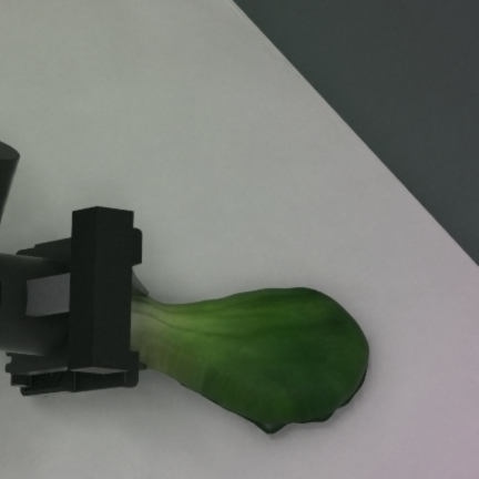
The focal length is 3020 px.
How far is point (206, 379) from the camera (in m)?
1.831
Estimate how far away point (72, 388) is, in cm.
177.6
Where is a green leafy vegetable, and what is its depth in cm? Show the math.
Position in the image: (265, 357)
Edge pixels: (148, 368), (369, 355)
Span in pixels = √((369 - 148)² + (368 - 355)²) = 221 px
True span ≈ 13.5 cm
Depth = focal length × true span / span in pixels = 3020 × 13.5 / 221 = 184.5 cm
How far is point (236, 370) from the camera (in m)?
1.823
